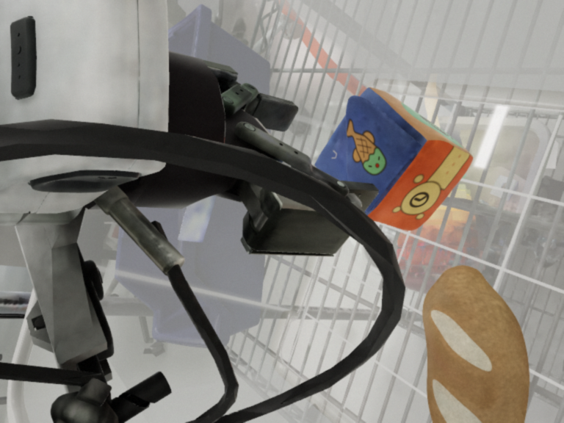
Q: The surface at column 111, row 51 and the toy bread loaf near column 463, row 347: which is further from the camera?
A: the toy bread loaf near column 463, row 347
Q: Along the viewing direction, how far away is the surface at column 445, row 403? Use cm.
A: roughly 28.6 cm
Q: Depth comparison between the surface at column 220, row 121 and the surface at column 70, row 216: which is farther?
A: the surface at column 220, row 121
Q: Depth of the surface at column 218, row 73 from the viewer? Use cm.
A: roughly 28.0 cm
